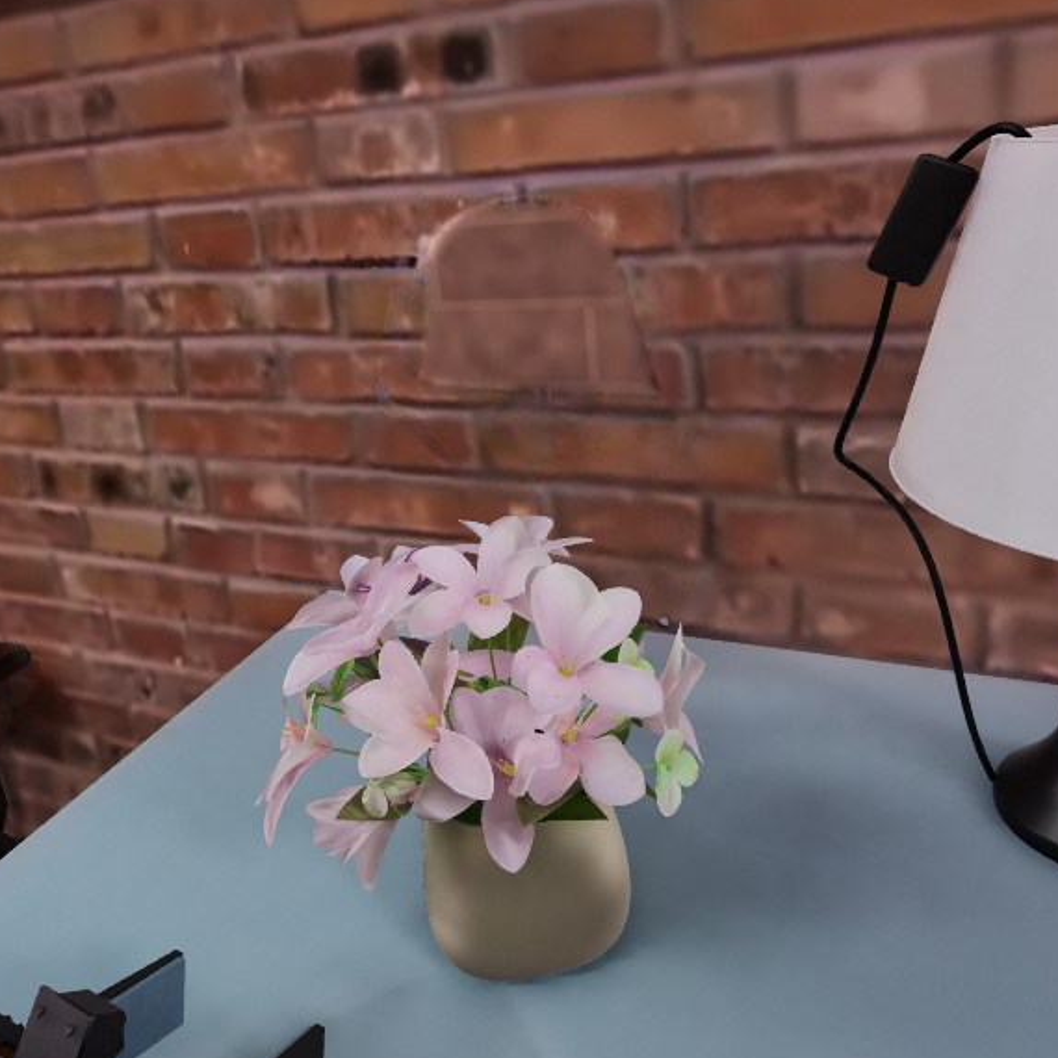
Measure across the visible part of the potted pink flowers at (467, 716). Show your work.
Actual size: about 17.8 cm
Edges: (302, 608), (615, 813)
Size in the image = sqrt((615 - 302)^2 + (813 - 608)^2) = 374 px
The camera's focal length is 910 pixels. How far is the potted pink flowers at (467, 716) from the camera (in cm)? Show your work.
Depth = focal length * actual size / size in the image = 910 * 17.8 / 374 = 43.3 cm
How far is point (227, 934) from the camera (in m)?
0.474
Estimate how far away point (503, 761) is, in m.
0.384
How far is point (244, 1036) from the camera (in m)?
0.417
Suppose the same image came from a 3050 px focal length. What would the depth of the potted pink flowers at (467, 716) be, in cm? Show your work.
Depth = focal length * actual size / size in the image = 3050 * 17.8 / 374 = 145.2 cm
